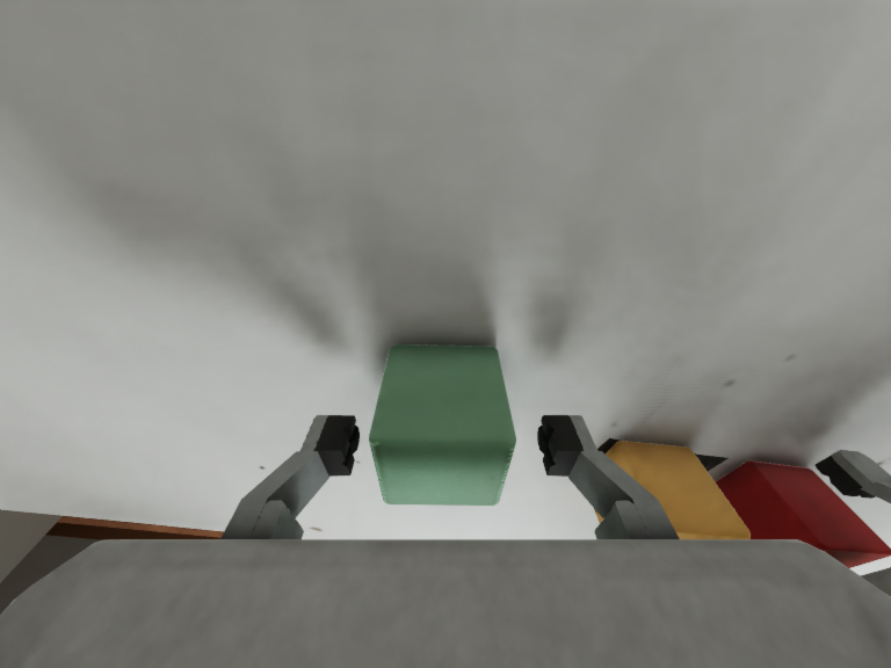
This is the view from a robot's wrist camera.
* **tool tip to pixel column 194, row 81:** 0.131 meters
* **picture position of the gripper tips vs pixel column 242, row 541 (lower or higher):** higher
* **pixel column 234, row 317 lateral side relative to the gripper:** left
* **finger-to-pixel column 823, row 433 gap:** 0.220 meters
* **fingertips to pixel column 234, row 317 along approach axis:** 0.024 meters
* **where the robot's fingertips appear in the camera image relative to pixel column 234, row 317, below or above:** below
